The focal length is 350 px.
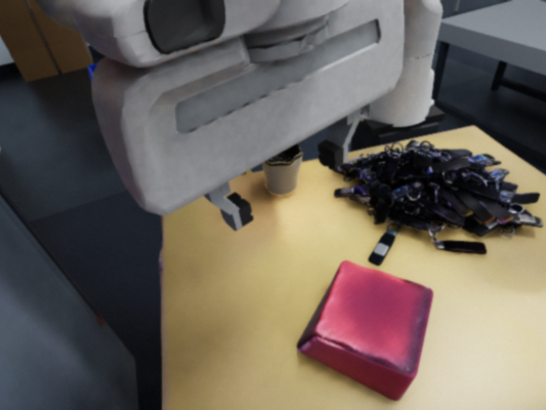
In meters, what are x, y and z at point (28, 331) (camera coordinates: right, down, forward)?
(-0.556, 0.287, 0.778)

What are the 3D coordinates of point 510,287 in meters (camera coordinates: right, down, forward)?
(0.315, 0.110, 0.468)

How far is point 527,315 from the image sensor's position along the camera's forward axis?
438 millimetres

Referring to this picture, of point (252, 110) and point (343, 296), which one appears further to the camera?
point (343, 296)

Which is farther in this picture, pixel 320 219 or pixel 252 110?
pixel 320 219

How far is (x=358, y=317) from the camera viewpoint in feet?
1.300

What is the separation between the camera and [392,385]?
14.35 inches

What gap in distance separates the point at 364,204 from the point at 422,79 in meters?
0.319

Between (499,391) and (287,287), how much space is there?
0.266 m

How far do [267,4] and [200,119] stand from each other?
0.193 feet

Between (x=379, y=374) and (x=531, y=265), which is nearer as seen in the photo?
(x=379, y=374)

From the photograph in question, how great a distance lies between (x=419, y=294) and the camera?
0.409 metres

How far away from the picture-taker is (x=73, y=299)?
1.066 meters

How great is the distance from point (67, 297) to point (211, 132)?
1.084 metres

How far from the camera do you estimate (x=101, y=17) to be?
0.118 metres

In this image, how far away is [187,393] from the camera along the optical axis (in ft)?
1.321

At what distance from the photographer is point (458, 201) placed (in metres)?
0.540

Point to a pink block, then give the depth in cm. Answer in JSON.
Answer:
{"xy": [379, 312], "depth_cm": 39.8}
